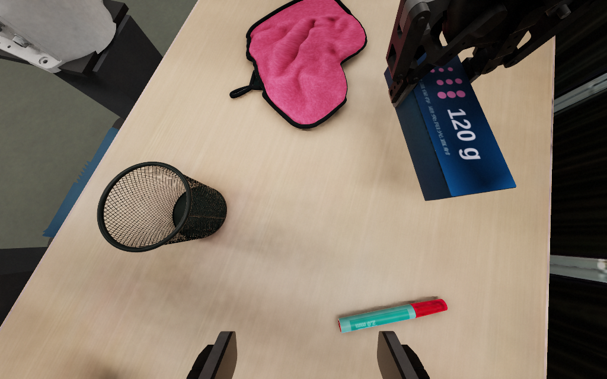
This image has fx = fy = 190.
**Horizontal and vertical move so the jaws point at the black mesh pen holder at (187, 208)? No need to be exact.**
left: 12 cm, up: 5 cm

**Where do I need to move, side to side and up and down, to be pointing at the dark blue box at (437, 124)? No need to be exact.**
right: 13 cm, up: 13 cm

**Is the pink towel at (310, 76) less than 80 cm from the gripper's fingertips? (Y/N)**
Y

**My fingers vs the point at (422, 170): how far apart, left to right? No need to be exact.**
right: 12 cm

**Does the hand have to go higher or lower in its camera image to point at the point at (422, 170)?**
up

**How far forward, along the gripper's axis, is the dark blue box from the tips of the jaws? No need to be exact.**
10 cm

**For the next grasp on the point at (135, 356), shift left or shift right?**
left

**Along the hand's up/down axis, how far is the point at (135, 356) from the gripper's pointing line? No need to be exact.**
down: 16 cm

